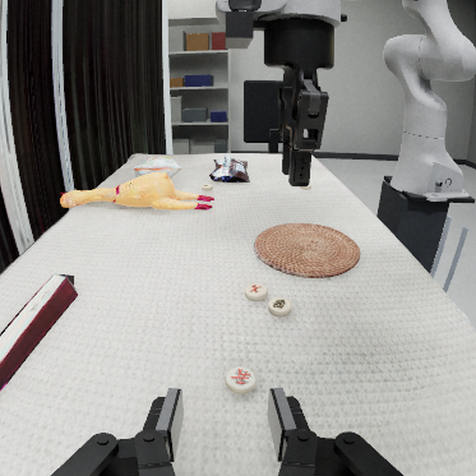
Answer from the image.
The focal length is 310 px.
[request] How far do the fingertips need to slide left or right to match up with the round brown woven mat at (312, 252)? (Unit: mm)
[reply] right 124 mm
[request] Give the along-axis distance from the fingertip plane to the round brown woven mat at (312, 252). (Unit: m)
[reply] about 0.286 m
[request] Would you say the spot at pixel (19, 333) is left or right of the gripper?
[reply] left
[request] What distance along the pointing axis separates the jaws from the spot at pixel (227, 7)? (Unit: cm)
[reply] about 12.0 cm
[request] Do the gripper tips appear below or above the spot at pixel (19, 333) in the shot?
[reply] below
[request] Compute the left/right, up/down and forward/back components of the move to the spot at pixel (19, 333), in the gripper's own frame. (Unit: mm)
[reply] left 198 mm; down 23 mm; forward 100 mm
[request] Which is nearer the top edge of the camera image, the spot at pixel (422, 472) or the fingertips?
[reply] the fingertips
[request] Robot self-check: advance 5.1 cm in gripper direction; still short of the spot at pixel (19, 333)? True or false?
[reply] true
